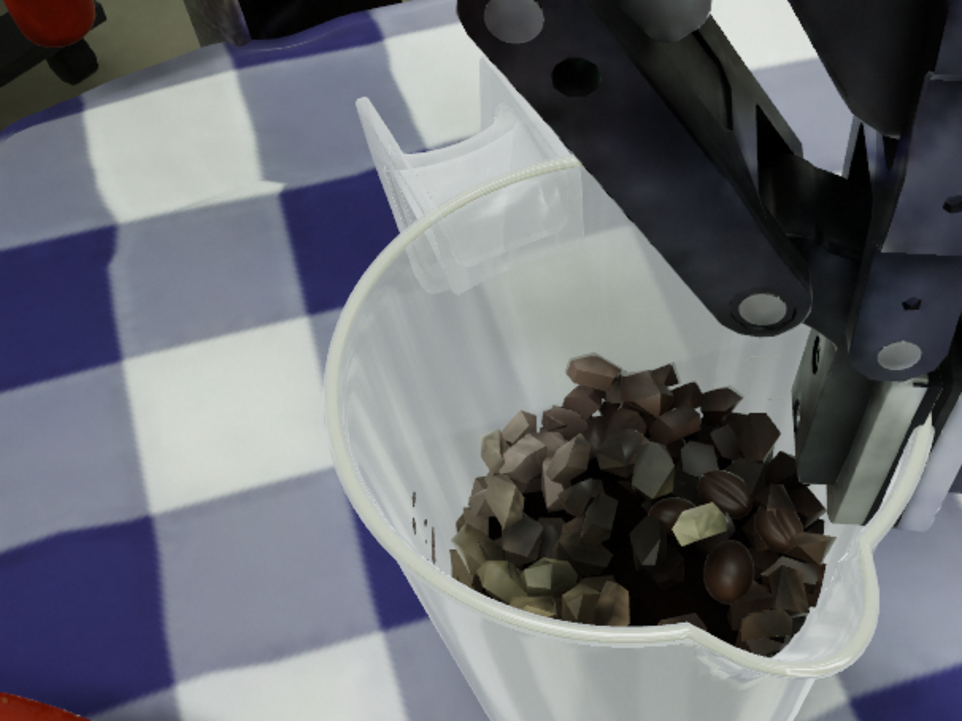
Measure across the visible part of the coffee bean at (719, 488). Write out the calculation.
Physical span ≈ 1.0 cm
Edge pixels: (700, 478), (752, 507)
Span in the image = √((752 - 700)² + (507 - 478)²) = 60 px
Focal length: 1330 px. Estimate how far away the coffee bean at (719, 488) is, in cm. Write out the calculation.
Depth = focal length × physical span / span in the image = 1330 × 1.0 / 60 = 22.2 cm
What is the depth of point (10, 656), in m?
0.26
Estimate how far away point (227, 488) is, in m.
0.28
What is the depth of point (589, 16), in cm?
12.2
